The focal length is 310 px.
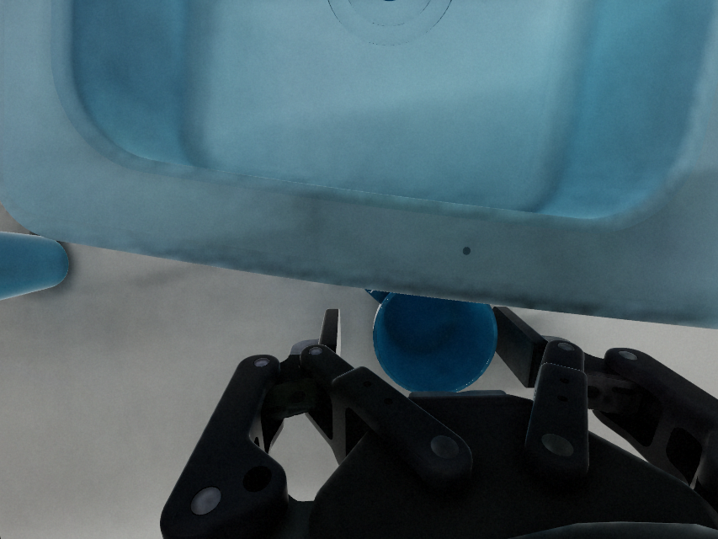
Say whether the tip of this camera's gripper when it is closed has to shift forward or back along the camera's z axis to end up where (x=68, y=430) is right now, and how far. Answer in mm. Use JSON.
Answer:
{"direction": "forward", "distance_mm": 24}

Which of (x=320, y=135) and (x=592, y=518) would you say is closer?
(x=592, y=518)

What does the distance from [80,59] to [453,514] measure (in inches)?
5.67

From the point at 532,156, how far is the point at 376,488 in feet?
0.46

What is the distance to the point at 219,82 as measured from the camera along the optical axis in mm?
135

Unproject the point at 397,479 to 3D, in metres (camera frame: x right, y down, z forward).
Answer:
(0.008, 0.046, 0.068)

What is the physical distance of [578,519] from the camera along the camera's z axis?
0.198ft

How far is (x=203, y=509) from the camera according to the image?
2.36 inches

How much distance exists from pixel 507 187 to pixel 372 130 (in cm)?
6.6

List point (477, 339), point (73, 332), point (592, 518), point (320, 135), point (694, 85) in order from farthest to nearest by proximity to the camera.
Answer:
point (73, 332), point (477, 339), point (320, 135), point (694, 85), point (592, 518)

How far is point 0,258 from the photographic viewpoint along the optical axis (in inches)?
5.72

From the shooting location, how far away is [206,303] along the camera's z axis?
0.610ft

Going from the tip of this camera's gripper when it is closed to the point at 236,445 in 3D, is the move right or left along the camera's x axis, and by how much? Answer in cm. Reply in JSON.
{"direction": "left", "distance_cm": 5.8}

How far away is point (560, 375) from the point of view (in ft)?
0.30

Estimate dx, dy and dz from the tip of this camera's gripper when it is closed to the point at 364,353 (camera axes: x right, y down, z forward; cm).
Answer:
(-2.6, 2.6, 1.8)

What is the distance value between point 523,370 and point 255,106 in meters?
0.16

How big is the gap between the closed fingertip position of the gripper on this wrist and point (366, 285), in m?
0.09

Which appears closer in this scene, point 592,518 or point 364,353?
point 592,518

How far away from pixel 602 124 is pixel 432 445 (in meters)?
0.12

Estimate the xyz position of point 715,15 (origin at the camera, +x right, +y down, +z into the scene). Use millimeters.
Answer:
(91, -65, 80)

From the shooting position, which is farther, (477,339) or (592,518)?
(477,339)

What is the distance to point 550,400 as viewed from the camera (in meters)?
0.08

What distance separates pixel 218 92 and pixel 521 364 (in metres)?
0.18

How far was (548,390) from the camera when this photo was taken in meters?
0.09

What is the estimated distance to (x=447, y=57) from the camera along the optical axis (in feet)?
0.45

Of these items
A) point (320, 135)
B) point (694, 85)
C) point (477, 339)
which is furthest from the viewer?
point (477, 339)

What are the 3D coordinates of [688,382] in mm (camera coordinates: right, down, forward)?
(100, 34, 95)
